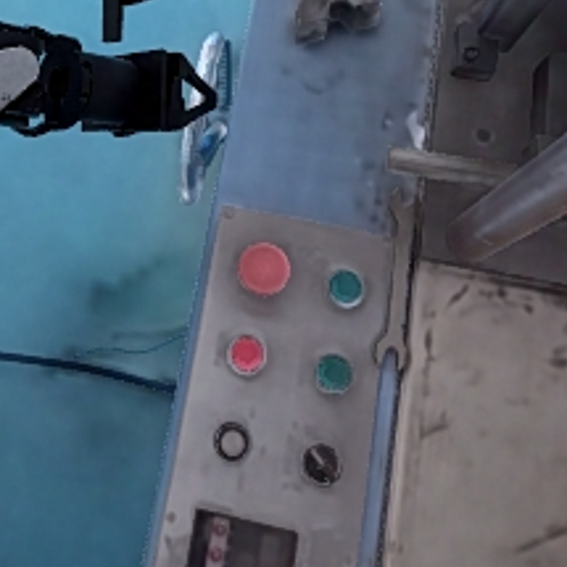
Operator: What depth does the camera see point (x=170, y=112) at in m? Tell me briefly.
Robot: The camera sees point (x=170, y=112) at a depth of 0.628m.
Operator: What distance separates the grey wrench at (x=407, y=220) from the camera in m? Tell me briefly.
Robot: The grey wrench at (x=407, y=220) lies at roughly 0.655m from the camera.
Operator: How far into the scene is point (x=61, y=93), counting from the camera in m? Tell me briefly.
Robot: From where the picture was taken, point (x=61, y=93) is about 0.596m away.
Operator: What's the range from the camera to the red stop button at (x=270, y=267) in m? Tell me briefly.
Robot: Along the camera's viewing axis, the red stop button at (x=270, y=267) is 0.608m out.
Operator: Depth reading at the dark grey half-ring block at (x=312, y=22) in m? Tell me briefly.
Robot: The distance from the camera to the dark grey half-ring block at (x=312, y=22) is 0.644m.
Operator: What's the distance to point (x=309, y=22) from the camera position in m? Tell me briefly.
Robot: Looking through the camera, point (x=309, y=22) is about 0.643m away.
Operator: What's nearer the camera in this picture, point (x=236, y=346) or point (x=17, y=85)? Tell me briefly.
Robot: Of point (x=236, y=346) and point (x=17, y=85), the one in front from the camera's view is point (x=17, y=85).
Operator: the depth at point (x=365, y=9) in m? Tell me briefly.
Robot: Looking through the camera, point (x=365, y=9) is about 0.650m away.
